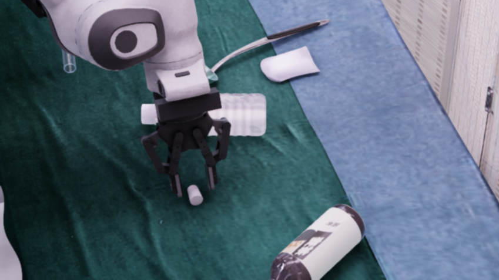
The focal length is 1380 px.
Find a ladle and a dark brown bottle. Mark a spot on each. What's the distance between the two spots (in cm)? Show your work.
Ladle: at (305, 26), depth ≈ 235.9 cm
Dark brown bottle: at (317, 240), depth ≈ 195.9 cm
Offset in the image plane ≈ 32.8 cm
Depth offset = 235.9 − 195.9 = 40.0 cm
Straight-line distance = √(offset in the image plane² + depth offset²) = √(32.8² + 40.0²) = 51.7 cm
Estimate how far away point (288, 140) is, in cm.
218.6
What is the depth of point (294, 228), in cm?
205.8
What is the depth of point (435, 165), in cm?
215.2
